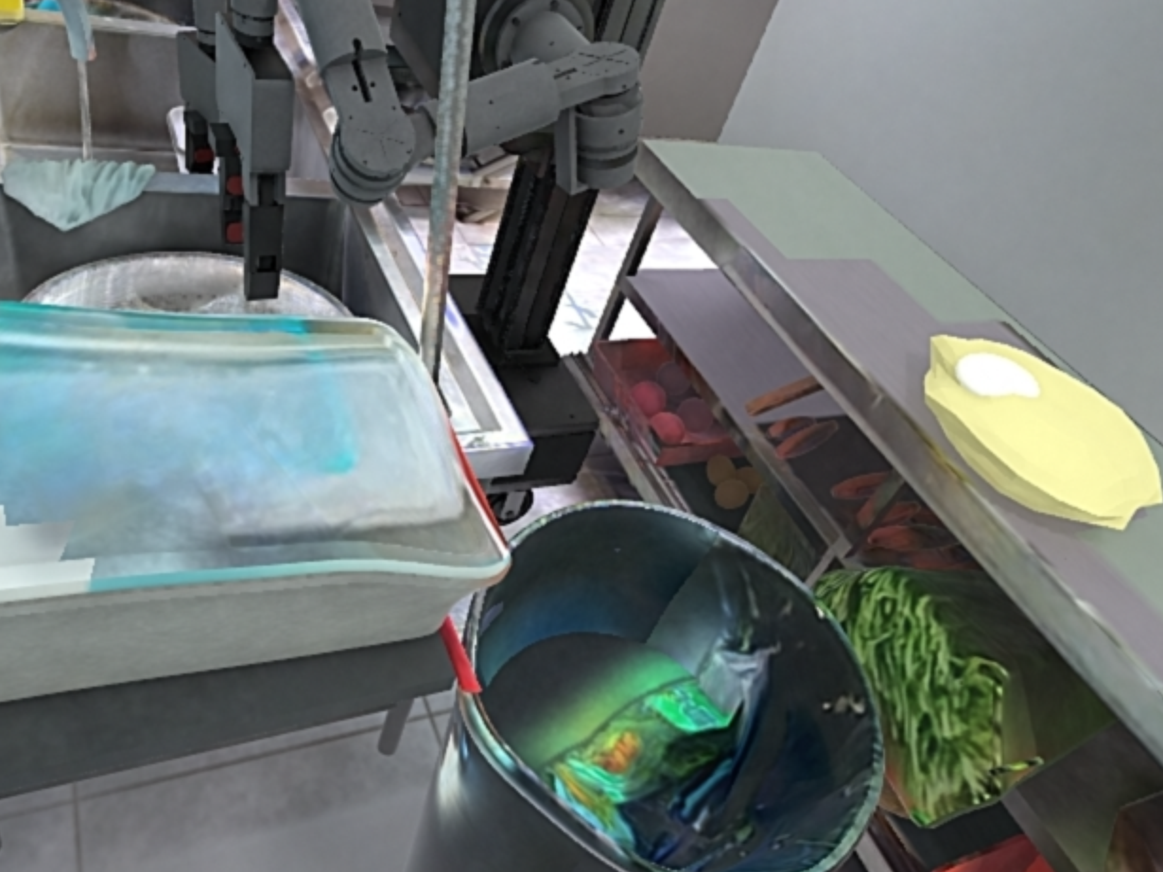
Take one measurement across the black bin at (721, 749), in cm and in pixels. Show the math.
Physical span ≈ 42.8 cm
Edge pixels: (442, 741), (856, 846)
Apparent span = √((856 − 442)² + (846 − 741)²) = 427 px
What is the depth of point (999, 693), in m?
1.192
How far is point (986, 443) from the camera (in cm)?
120.6
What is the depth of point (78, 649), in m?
0.655
